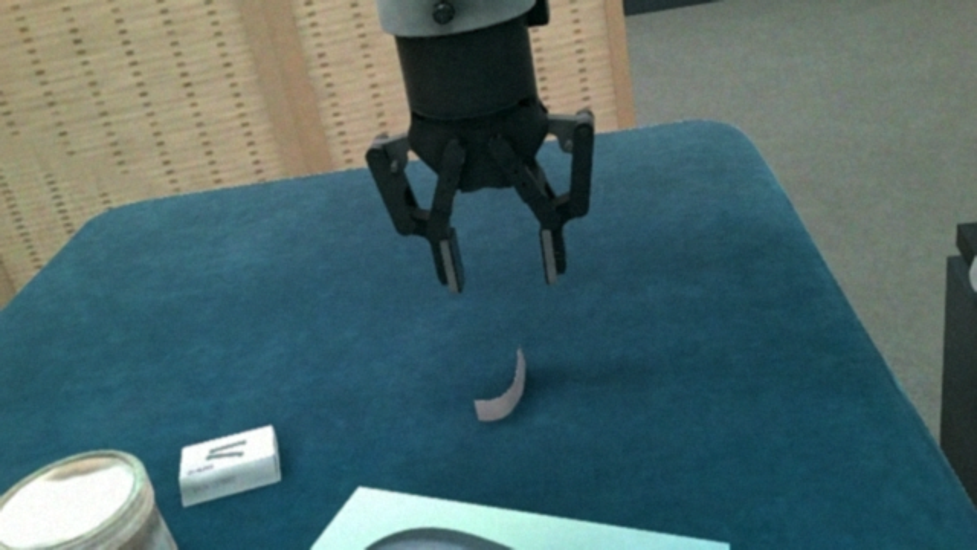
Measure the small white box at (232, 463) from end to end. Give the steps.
Physical size ~ 6.1 cm
Opposite edges: (178, 478), (277, 452)
Size in the image = sqrt((277 - 178)**2 + (478 - 452)**2) = 102 px
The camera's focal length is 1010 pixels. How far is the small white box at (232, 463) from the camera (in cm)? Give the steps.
Distance from the camera = focal length * physical size / size in the image = 1010 * 6.1 / 102 = 60.4 cm
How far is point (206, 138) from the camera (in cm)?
142.8
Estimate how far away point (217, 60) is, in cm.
138.5
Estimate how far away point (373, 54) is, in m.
1.421
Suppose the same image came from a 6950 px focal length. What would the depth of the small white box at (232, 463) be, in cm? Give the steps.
Distance from the camera = focal length * physical size / size in the image = 6950 * 6.1 / 102 = 415.6 cm
